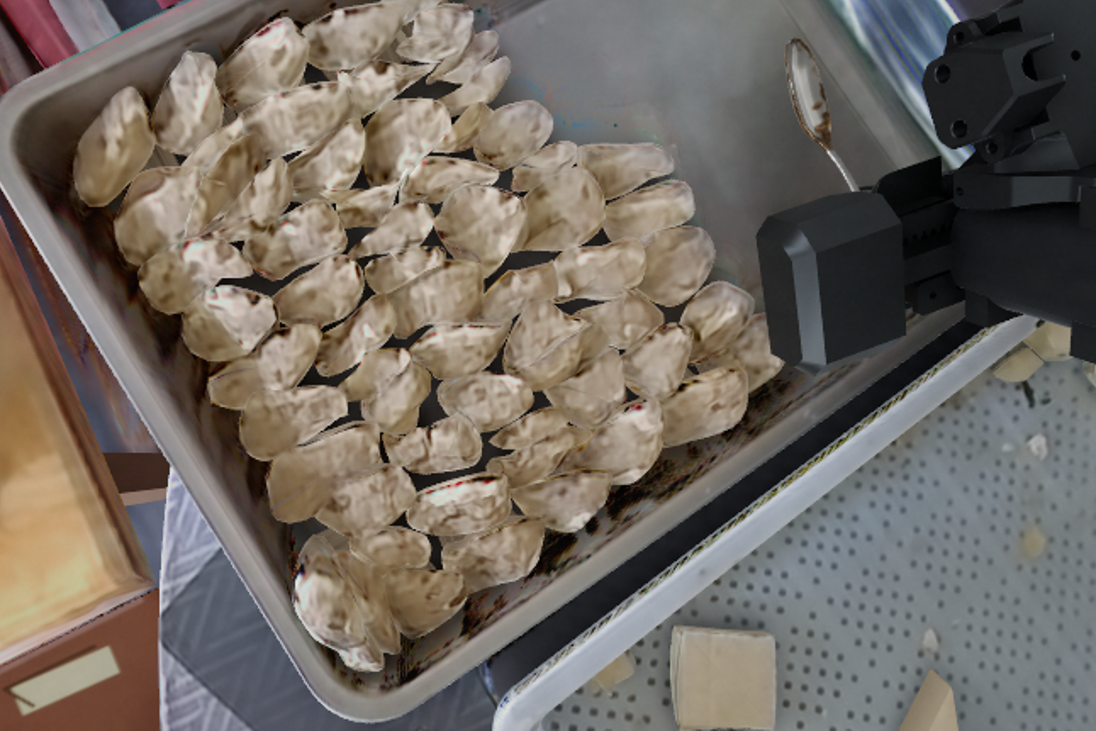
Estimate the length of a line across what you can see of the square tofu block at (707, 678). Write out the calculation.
Actual span ≈ 5.6 cm
Endpoints: (670, 678), (777, 678)
Apparent span = 777 − 670 = 107 px
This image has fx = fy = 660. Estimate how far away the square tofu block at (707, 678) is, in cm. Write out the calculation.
Depth = focal length × actual span ÷ apparent span = 660 × 5.6 ÷ 107 = 34.5 cm
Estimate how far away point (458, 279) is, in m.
0.331
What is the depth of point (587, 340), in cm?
33.7
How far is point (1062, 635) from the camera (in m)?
0.383
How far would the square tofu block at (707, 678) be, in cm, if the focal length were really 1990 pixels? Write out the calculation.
Depth = focal length × actual span ÷ apparent span = 1990 × 5.6 ÷ 107 = 104.1 cm
